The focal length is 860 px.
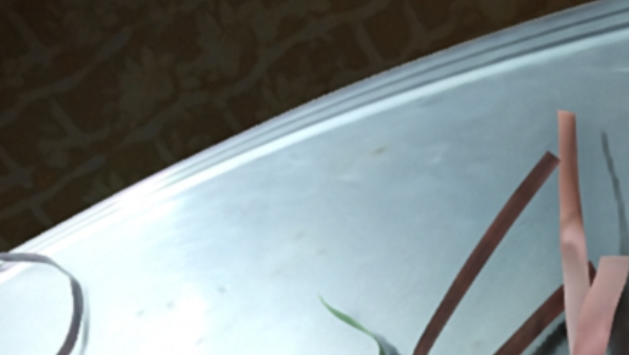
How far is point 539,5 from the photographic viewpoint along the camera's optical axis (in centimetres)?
86.6

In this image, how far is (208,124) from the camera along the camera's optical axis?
90.8cm

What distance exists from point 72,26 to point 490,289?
0.710m

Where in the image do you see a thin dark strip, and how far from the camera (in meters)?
(35, 257), 0.410 meters

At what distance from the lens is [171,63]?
0.876 m

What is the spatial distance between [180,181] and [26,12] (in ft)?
1.715

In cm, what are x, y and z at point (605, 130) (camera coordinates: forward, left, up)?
(25.8, -8.5, 1.3)

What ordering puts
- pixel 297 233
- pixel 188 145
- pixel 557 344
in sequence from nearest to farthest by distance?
pixel 557 344 → pixel 297 233 → pixel 188 145

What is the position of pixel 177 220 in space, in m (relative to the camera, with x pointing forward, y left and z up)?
(0.370, 0.059, -0.019)

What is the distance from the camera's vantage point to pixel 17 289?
15.93 inches

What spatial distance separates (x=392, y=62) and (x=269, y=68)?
0.407ft

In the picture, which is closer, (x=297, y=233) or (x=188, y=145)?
(x=297, y=233)

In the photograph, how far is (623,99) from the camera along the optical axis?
0.873 ft

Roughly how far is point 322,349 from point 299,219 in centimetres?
7.8

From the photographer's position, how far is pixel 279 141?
375mm

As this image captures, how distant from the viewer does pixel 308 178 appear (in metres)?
0.335

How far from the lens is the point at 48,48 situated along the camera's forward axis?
86.3 centimetres
